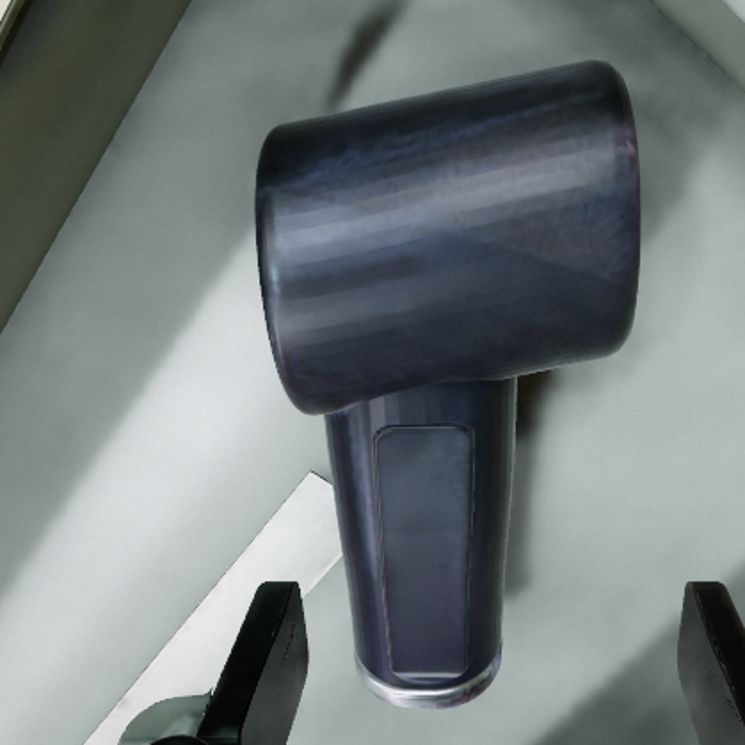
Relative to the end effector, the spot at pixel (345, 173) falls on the left.
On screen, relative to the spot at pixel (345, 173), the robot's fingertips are lower.
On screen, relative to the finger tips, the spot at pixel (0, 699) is lower.
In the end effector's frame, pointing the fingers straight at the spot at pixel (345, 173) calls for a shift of 27mm left and 78mm up.
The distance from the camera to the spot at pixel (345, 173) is 150mm.
